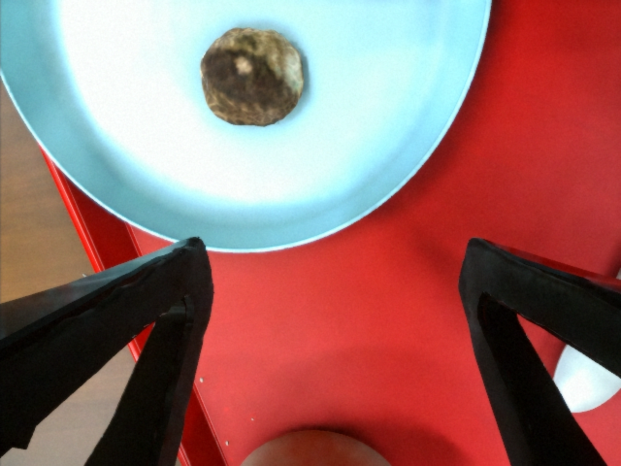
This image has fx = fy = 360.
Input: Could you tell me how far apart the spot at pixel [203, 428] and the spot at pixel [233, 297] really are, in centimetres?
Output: In the real scene, the spot at pixel [203, 428] and the spot at pixel [233, 297] are separated by 8 cm, point to point.
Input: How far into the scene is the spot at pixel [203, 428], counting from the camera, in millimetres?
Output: The estimated depth of the spot at pixel [203, 428] from the camera is 199 mm.
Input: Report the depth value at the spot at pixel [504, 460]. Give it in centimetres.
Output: The distance from the camera to the spot at pixel [504, 460] is 19 cm.
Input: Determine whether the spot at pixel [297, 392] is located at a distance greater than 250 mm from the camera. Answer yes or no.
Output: no
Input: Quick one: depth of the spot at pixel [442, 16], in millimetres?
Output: The spot at pixel [442, 16] appears at a camera distance of 141 mm.
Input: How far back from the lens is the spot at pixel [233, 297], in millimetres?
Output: From the viewpoint of this photo, the spot at pixel [233, 297] is 182 mm away.
